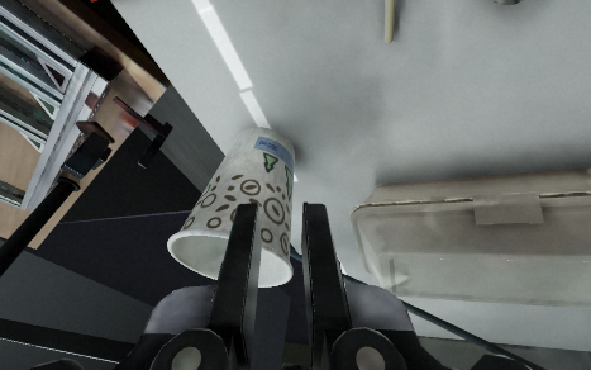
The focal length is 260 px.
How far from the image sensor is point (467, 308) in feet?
1.626

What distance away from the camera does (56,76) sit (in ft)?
1.106

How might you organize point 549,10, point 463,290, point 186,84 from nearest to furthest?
point 549,10 < point 186,84 < point 463,290

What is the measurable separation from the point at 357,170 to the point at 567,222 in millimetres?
149

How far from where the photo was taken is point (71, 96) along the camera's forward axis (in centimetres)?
35.3

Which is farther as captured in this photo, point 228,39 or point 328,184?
point 328,184

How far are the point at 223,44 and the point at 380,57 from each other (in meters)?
0.106

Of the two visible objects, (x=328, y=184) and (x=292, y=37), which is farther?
(x=328, y=184)

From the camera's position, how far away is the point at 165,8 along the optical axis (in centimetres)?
16.7

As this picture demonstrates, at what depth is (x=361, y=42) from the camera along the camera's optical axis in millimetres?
168

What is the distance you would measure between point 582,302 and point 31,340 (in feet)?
2.212

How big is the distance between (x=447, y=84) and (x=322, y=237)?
17.0 centimetres

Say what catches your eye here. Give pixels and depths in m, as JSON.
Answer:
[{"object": "chopstick", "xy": [389, 9], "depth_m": 0.142}, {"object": "rectangular container", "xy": [543, 248], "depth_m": 0.187}]

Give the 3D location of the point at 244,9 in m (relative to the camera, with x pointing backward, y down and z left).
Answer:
(-0.162, -0.108, 0.032)

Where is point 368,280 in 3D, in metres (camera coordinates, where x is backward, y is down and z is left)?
(-0.465, 0.167, -0.127)

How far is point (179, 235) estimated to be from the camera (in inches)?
6.16

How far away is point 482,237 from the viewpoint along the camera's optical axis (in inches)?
7.85

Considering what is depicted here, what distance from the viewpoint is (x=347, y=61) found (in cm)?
17.8
